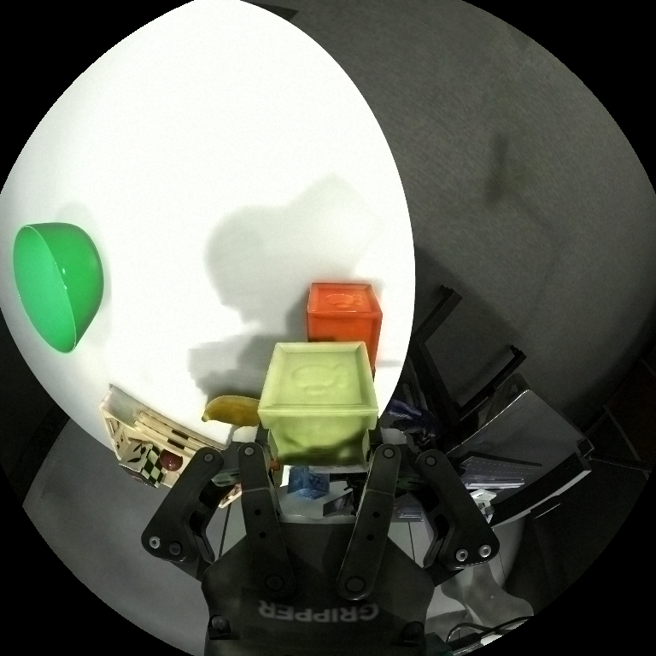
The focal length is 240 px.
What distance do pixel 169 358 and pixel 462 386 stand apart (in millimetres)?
1542

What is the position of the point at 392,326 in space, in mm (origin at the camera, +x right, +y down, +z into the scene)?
(64, -1, 238)

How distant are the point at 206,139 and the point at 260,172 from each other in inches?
2.38

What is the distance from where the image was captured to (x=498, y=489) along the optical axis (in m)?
0.413

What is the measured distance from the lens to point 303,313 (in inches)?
9.09

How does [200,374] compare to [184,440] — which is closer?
[200,374]

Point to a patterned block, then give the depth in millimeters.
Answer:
[139, 466], 332 millimeters

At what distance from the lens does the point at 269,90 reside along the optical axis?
12.3 centimetres

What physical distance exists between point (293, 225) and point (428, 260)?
89.9 centimetres

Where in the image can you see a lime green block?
[321,377]

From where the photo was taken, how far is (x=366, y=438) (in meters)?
0.108

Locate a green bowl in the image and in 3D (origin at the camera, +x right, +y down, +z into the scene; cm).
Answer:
(61,266), at (-23.1, -5.3, 11.5)

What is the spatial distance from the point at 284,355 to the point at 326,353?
24 mm

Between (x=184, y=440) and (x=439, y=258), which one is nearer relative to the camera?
(x=184, y=440)

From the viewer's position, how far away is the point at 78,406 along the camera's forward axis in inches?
14.51

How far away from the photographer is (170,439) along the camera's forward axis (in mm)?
317

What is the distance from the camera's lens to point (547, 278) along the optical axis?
37.27 inches

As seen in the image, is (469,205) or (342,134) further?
(469,205)

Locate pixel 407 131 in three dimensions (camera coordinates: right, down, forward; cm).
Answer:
(29.2, -72.5, 66.5)

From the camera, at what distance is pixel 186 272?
206mm
